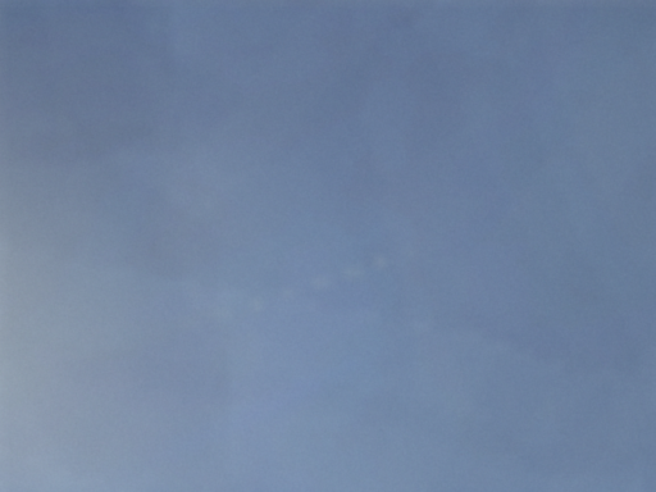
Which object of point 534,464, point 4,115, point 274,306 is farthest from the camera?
point 4,115

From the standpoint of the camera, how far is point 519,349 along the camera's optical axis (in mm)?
315

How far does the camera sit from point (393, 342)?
0.32m

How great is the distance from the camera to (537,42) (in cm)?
33.9

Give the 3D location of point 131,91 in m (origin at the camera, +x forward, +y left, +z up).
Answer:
(0.350, 0.031, 0.024)

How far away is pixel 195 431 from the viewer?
1.049 feet

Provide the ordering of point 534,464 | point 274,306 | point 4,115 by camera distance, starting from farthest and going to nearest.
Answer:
point 4,115
point 274,306
point 534,464

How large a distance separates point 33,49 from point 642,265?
10.6 cm

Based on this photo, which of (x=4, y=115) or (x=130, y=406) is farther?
(x=4, y=115)

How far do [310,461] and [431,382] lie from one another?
0.80 inches

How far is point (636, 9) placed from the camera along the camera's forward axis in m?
0.34

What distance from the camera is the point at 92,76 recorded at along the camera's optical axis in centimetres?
35.3

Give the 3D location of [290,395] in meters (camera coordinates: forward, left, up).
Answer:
(0.319, 0.005, -0.021)

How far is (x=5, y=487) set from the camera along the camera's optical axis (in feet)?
1.06

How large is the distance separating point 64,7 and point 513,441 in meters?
0.11

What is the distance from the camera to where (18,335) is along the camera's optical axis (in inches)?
13.14

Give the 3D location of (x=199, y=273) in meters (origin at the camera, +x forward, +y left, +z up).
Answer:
(0.332, 0.019, -0.004)

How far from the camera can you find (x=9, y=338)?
1.095 feet

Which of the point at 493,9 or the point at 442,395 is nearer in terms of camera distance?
the point at 442,395

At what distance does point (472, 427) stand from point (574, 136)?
0.05m

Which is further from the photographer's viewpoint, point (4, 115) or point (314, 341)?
point (4, 115)

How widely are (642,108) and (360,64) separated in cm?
4.4

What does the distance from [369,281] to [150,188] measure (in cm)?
3.9
